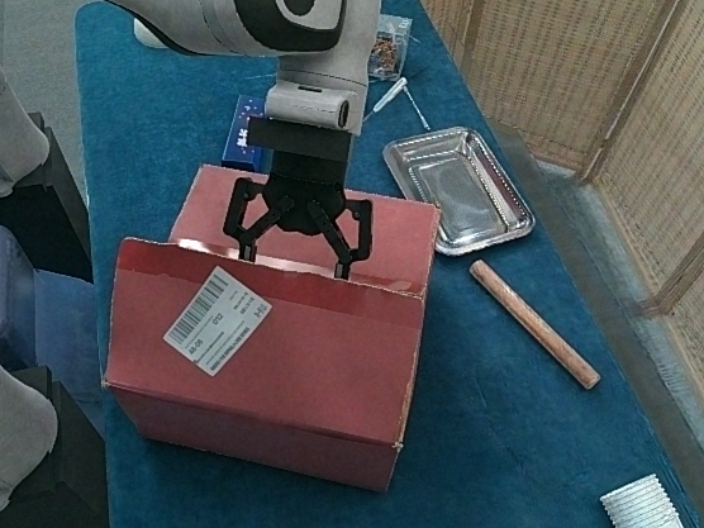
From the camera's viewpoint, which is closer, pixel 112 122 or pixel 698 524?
pixel 698 524

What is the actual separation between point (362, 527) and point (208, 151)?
2.212ft

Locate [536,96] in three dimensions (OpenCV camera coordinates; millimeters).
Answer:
(573, -520, 2064)

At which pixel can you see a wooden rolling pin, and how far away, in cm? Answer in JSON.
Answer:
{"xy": [496, 288], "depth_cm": 98.0}

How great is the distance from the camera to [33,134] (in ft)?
3.505

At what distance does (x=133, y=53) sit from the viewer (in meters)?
1.283

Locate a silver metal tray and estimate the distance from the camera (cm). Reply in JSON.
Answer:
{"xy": [484, 212], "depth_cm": 109.2}

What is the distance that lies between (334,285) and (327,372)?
94mm

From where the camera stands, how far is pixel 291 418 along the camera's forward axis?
2.255ft

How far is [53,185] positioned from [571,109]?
1.541 metres

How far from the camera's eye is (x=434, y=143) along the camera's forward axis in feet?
3.805

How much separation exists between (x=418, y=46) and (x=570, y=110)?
2.916ft

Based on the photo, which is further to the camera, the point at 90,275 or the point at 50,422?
the point at 90,275

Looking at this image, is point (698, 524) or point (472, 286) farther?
point (472, 286)

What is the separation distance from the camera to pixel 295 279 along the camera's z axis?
2.147ft

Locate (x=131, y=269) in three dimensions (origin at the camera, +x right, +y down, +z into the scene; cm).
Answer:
(-22.4, 0.5, 67.0)

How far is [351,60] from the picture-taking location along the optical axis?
1.979 feet

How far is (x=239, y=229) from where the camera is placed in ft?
2.165

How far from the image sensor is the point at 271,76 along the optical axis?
1265 millimetres
